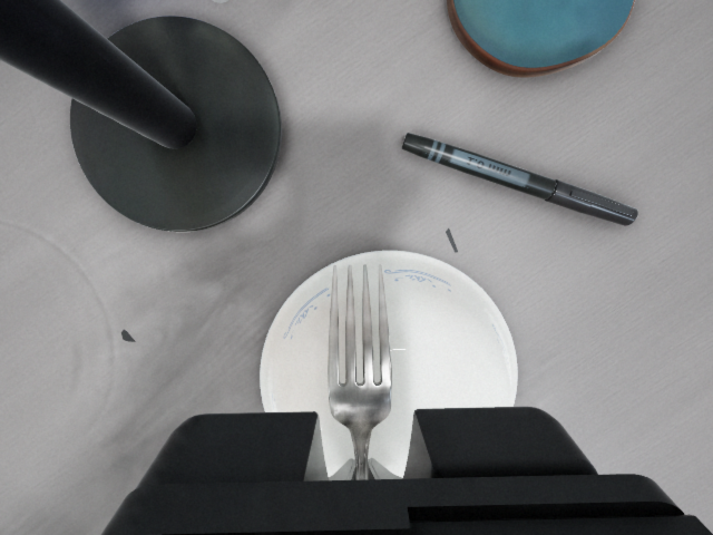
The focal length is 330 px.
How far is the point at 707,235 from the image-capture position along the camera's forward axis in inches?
7.72

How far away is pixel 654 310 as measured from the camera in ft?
0.654

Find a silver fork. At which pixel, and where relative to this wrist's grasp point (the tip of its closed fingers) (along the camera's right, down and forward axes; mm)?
(363, 411), offset (1, -32, -18)

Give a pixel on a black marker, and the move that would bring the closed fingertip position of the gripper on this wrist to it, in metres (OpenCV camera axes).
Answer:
(531,180), offset (0.095, -0.135, 0.040)

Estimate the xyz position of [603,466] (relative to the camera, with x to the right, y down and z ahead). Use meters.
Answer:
(0.155, 0.125, 0.206)

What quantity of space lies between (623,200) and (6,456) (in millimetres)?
409

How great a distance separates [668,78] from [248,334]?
28.8cm

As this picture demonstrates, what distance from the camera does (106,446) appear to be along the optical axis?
205 millimetres

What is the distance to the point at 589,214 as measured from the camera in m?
0.187

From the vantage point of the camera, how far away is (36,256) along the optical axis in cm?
19.6

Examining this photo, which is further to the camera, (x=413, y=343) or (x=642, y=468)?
(x=642, y=468)

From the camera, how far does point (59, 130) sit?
0.191 meters

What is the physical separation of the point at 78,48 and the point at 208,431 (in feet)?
0.430

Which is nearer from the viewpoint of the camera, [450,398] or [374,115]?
[450,398]

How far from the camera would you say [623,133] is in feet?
0.629

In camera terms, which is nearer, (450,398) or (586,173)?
(450,398)

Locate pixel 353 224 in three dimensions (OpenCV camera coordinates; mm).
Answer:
(-2, -25, 195)

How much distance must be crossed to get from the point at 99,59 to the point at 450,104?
0.539ft

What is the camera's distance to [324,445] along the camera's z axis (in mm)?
154
